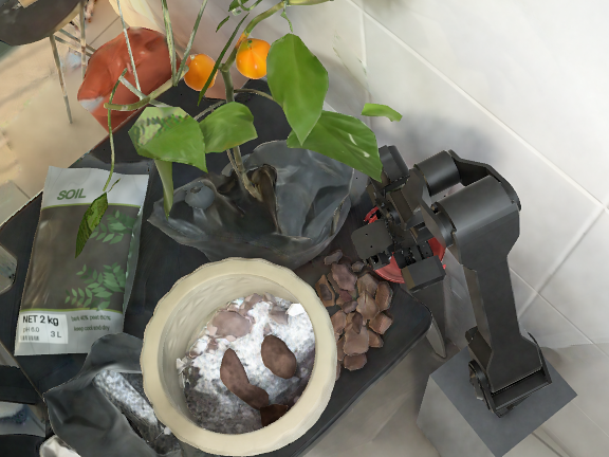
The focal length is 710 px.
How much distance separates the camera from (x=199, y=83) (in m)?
0.71

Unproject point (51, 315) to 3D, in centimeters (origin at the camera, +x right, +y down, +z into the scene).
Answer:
(-43.8, 15.1, 123.0)

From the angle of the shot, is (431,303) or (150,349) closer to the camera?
(150,349)

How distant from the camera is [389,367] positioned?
119.1 cm

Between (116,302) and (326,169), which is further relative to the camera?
(116,302)

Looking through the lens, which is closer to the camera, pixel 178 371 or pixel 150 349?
pixel 150 349

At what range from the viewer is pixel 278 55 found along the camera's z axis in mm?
662

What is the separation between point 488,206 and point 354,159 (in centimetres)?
27.3

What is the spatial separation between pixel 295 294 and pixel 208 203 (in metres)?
0.32

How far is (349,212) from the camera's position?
1.29 metres

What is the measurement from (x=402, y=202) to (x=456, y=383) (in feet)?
0.89

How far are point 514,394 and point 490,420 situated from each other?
0.09 m

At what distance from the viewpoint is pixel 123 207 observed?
1.26 m

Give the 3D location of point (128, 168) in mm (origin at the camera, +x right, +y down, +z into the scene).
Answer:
(-340, -115, 1373)

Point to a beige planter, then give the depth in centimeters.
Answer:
(178, 333), 106.5 centimeters

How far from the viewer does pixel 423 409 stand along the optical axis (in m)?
1.41

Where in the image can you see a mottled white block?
(132, 410)

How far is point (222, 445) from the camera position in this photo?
0.89 metres

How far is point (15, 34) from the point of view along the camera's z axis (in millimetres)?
1490
